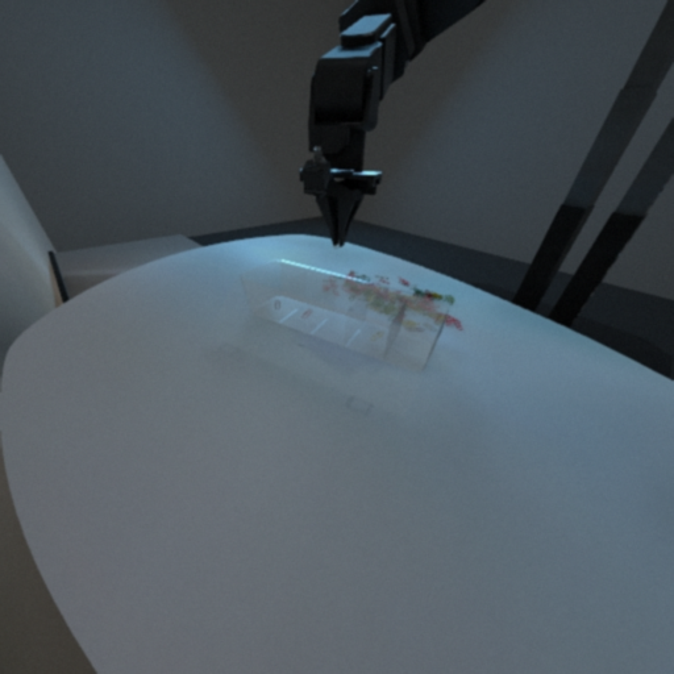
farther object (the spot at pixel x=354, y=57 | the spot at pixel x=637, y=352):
spot at pixel x=637, y=352
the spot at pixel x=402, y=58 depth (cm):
41.0
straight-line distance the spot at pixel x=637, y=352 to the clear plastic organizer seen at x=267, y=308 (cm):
104.4
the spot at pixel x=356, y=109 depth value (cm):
30.2
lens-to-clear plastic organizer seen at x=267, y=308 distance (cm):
33.5
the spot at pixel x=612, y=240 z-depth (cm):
56.7
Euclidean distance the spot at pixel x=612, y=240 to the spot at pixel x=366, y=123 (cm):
62.1
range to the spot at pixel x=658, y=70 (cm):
45.9
